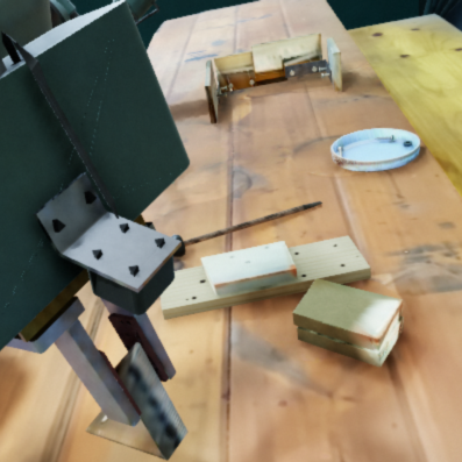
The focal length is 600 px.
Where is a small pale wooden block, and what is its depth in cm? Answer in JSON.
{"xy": [232, 267], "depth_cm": 52.0}
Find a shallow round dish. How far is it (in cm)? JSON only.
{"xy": [372, 156], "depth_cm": 69.7}
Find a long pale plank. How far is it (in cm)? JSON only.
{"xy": [317, 258], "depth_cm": 52.5}
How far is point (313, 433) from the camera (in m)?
0.38
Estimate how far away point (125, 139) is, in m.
0.24
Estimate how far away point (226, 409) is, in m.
0.41
